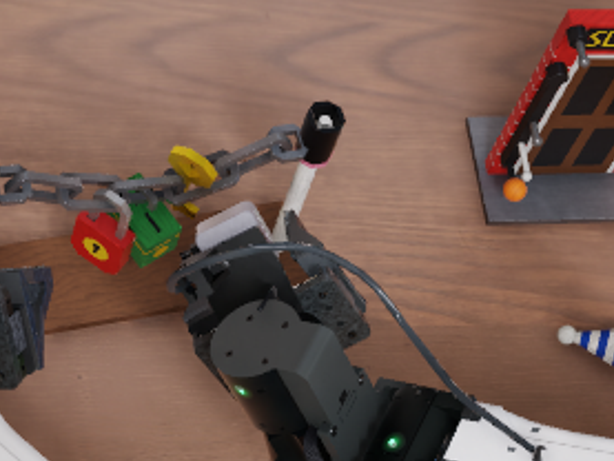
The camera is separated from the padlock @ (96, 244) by 1.33 m.
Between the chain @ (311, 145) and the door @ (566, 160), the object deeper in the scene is the door.
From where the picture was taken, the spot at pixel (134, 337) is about 1.40 m away.
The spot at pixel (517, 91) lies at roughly 1.58 m from the camera.
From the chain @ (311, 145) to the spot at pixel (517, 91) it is 0.34 m.
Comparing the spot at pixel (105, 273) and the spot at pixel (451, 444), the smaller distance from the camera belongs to the spot at pixel (451, 444).
